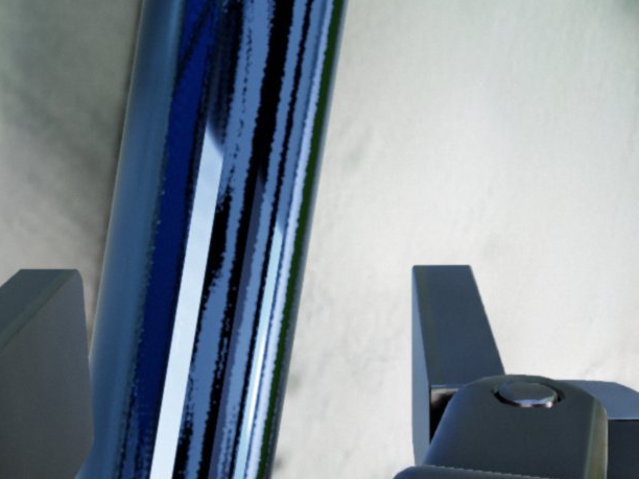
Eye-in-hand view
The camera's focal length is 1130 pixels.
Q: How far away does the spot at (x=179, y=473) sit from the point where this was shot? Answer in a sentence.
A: Looking through the camera, the spot at (x=179, y=473) is about 8.5 inches away.
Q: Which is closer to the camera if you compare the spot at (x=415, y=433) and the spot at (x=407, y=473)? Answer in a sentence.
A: Comparing the spot at (x=415, y=433) and the spot at (x=407, y=473), the smaller distance from the camera belongs to the spot at (x=407, y=473).
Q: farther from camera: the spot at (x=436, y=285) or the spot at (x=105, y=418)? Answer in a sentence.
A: Ranking the spot at (x=436, y=285) and the spot at (x=105, y=418) by depth, the farther comes out as the spot at (x=105, y=418).
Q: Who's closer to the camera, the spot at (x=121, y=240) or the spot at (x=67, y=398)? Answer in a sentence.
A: When the spot at (x=121, y=240) and the spot at (x=67, y=398) are compared by distance to the camera, the closer is the spot at (x=67, y=398).
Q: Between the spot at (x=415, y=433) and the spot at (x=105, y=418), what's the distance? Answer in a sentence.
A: The real-world distance between the spot at (x=415, y=433) and the spot at (x=105, y=418) is approximately 4.4 inches.
